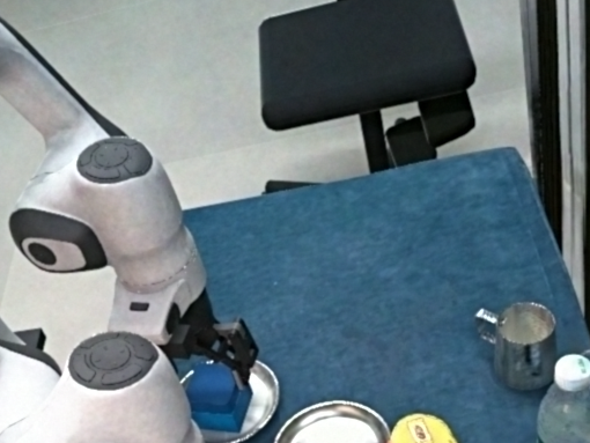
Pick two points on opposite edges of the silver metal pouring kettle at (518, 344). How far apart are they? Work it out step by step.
Actual size: about 9.6 cm
Opposite edges: (512, 305), (525, 389)
Apparent size = sqrt((525 - 512)^2 + (389 - 305)^2) = 85 px
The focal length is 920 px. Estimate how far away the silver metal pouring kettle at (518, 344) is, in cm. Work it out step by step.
Distance from the camera = focal length * actual size / apparent size = 920 * 9.6 / 85 = 103.9 cm
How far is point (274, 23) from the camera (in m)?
2.111
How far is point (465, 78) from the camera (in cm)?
181.9
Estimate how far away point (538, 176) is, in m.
2.055
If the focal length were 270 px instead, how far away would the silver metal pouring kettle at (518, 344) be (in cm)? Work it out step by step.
Distance from the camera = focal length * actual size / apparent size = 270 * 9.6 / 85 = 30.5 cm
